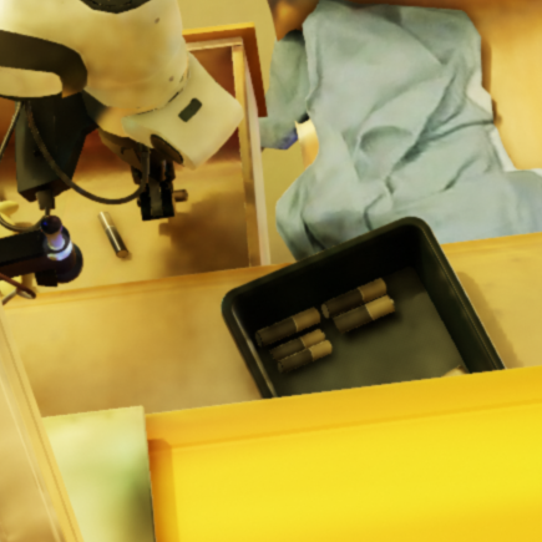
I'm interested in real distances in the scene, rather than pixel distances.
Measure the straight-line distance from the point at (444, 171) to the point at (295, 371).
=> 0.49 meters
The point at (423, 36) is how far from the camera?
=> 2.95 meters
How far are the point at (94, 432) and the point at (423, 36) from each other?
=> 1.09 meters
